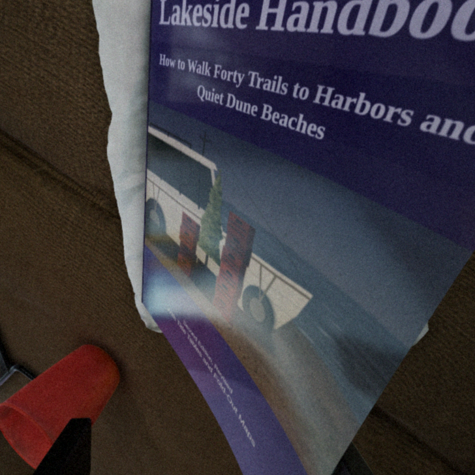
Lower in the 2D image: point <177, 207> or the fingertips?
In the 2D image, the fingertips appear lower than point <177, 207>.

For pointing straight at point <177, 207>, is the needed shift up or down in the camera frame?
Up in the wrist-cam view.

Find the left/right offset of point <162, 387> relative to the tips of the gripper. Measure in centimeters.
Roughly 3.9 cm left.

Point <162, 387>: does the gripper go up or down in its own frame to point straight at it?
You'd move down.

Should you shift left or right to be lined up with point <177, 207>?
The answer is left.

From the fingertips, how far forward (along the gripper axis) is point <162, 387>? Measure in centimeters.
About 16.1 cm, forward only.

